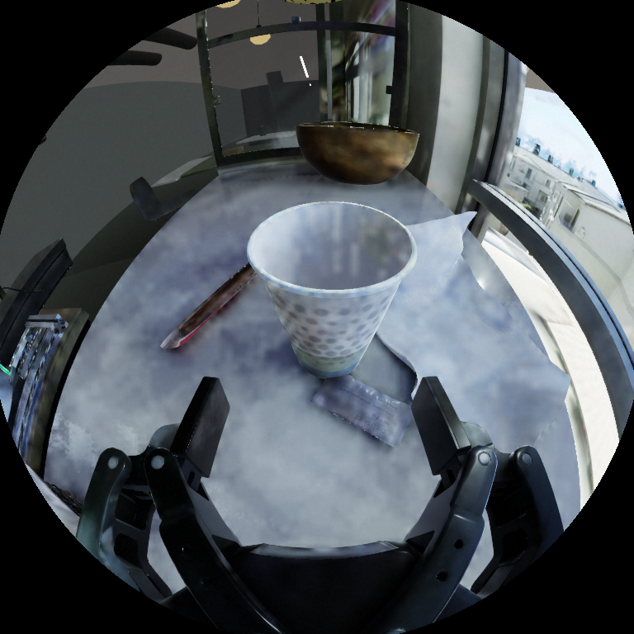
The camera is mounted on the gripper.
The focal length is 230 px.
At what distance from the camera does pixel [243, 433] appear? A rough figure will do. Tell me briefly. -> The range from the camera to pixel [243, 433] is 6 inches.
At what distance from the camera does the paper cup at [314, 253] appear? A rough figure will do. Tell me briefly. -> The range from the camera to the paper cup at [314, 253] is 6 inches.
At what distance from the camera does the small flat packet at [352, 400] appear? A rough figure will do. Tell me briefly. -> The range from the camera to the small flat packet at [352, 400] is 6 inches.
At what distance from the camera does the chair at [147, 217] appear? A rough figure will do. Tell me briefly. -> The range from the camera to the chair at [147, 217] is 52 inches.
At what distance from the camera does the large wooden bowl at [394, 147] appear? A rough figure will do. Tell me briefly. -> The range from the camera to the large wooden bowl at [394, 147] is 14 inches.
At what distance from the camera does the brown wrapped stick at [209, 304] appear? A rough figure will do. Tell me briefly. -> The range from the camera to the brown wrapped stick at [209, 304] is 9 inches.
